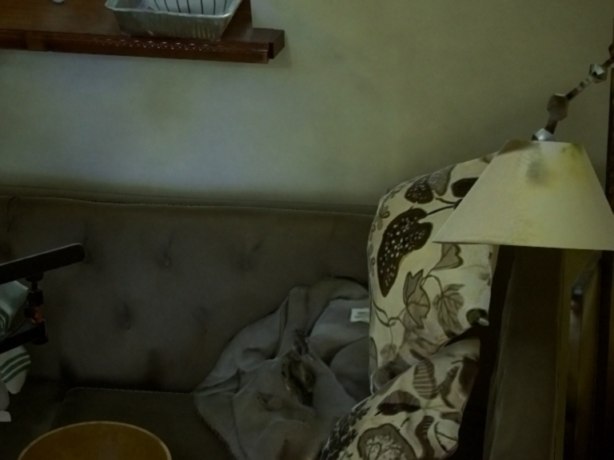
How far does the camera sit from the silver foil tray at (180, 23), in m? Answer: 4.32 m
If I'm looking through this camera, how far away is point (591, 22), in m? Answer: 4.28 m
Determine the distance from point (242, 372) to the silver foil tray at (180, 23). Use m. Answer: 0.68 m
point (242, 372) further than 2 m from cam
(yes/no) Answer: Yes
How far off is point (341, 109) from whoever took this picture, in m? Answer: 4.46 m
